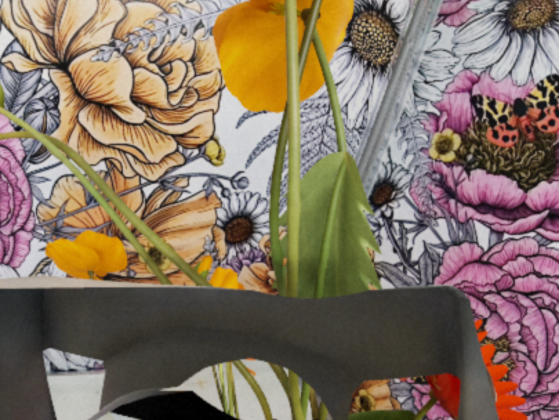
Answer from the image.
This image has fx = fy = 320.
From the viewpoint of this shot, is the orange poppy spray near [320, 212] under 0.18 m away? Yep
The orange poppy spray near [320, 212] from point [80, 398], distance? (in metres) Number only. 0.581
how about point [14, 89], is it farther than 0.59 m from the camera Nope
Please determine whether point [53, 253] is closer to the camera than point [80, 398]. Yep
